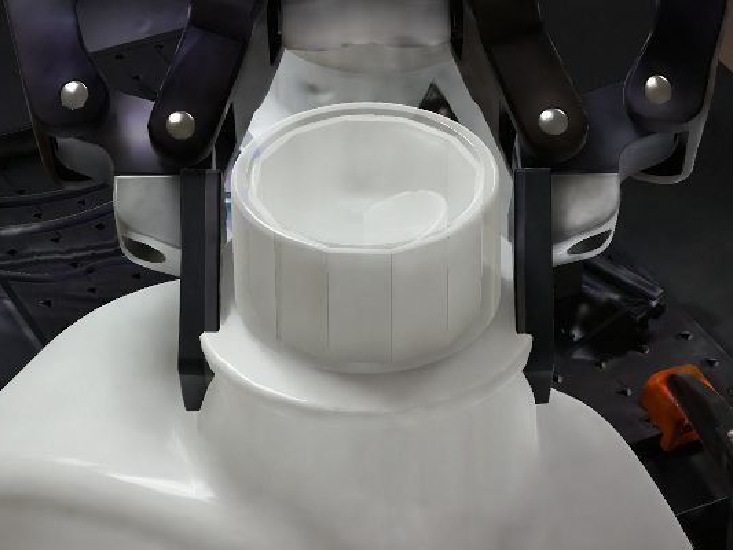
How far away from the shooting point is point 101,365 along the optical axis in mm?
563

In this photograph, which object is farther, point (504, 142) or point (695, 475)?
point (695, 475)

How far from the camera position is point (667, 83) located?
1.729ft

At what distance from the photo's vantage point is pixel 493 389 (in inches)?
19.86

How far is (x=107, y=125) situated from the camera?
532mm

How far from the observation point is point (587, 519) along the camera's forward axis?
1.786 ft

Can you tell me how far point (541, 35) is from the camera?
53.1 centimetres

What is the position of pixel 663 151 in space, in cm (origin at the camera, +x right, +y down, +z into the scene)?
(5.3, -2.2, 54.0)

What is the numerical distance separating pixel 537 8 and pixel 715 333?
106.8 cm

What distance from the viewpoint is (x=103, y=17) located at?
1845 millimetres

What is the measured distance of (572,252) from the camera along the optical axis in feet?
1.75

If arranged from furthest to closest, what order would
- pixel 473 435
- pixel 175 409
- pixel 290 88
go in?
pixel 290 88
pixel 175 409
pixel 473 435

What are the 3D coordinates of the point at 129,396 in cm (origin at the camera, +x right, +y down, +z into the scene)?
(-4.3, 2.2, 54.8)

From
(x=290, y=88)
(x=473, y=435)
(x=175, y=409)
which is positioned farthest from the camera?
(x=290, y=88)

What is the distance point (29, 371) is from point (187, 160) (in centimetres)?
7.8

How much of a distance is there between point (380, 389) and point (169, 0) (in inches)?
54.19

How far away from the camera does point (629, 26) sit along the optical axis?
1.83 metres

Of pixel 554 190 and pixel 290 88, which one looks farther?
pixel 290 88

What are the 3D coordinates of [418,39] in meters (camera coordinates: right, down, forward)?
(0.009, -0.043, 0.552)

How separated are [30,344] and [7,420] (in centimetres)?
103.2

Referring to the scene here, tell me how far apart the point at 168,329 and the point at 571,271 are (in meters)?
0.99

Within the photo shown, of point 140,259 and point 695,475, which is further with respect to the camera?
point 695,475
